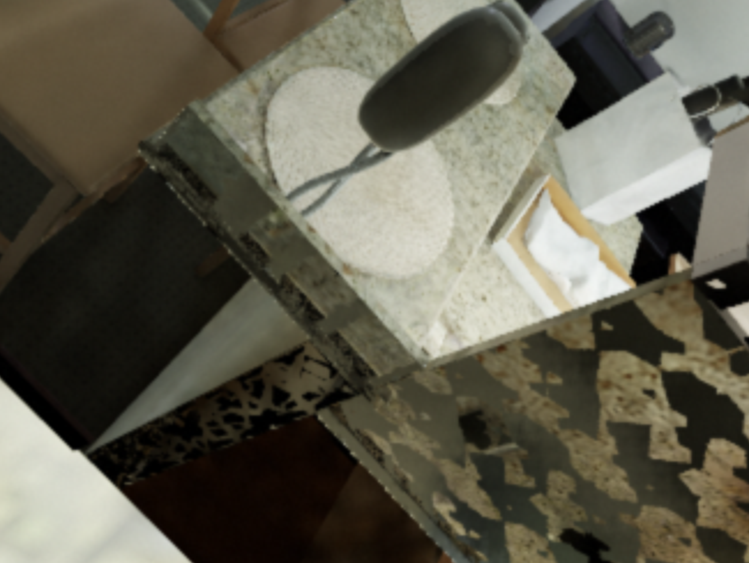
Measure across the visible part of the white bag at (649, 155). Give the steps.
Physical size ~ 26.8 cm
Opposite edges: (621, 99), (669, 195)
Size in pixels = sqrt((669 - 621)**2 + (195 - 99)**2) = 107 px
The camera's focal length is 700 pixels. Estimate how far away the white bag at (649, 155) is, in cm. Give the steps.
Distance = focal length * physical size / size in pixels = 700 * 26.8 / 107 = 175.3 cm
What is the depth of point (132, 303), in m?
1.845
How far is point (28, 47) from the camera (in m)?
1.212
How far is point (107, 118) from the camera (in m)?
1.249
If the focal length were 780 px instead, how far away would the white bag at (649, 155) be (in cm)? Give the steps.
Distance = focal length * physical size / size in pixels = 780 * 26.8 / 107 = 195.4 cm
